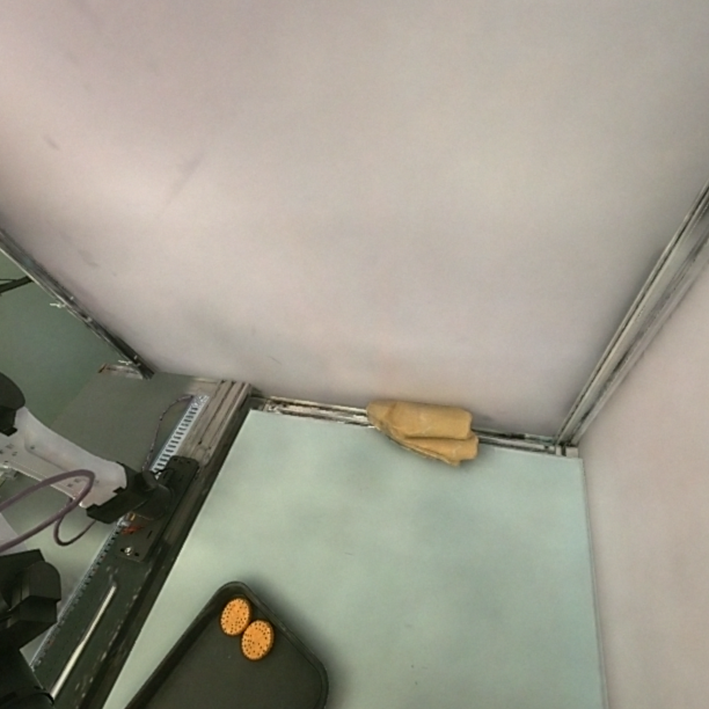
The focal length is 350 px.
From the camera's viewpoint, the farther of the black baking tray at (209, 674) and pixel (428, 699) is the black baking tray at (209, 674).
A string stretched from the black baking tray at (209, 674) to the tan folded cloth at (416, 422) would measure 523 mm.
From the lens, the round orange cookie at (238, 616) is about 563 mm away.
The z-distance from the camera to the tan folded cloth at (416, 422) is 689 mm.
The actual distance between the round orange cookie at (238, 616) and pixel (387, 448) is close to 375 mm.
